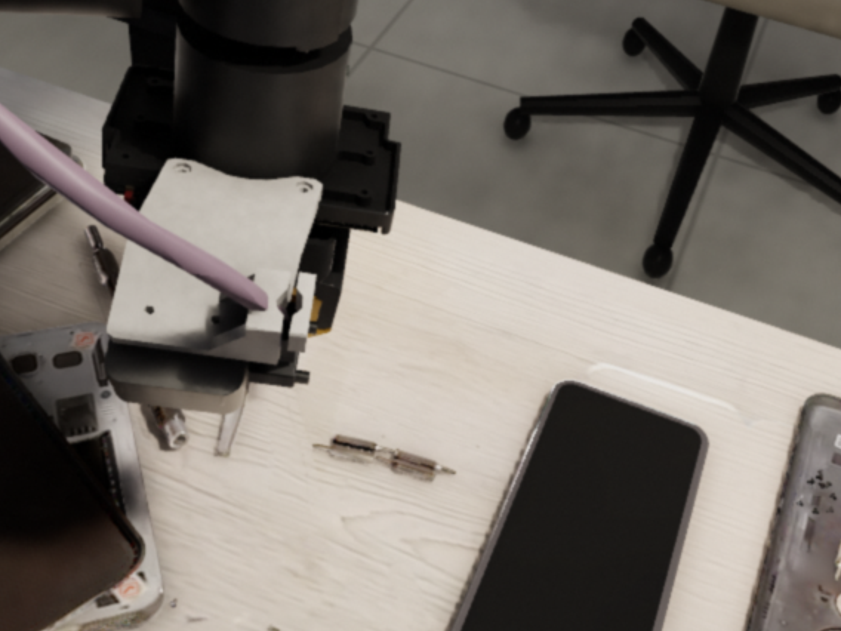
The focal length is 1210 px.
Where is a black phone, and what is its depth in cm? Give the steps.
Pixel: (585, 609)
Edge pixels: (494, 526), (670, 596)
Size in the image = √((670 − 494)² + (596 − 526)²) = 189 px
Physical size ≈ 7.1 cm
Distance from the camera = focal length × physical size / size in the image = 1210 × 7.1 / 189 = 45.5 cm
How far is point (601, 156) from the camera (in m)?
1.89
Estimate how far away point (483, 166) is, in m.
1.83
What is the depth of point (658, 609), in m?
0.45
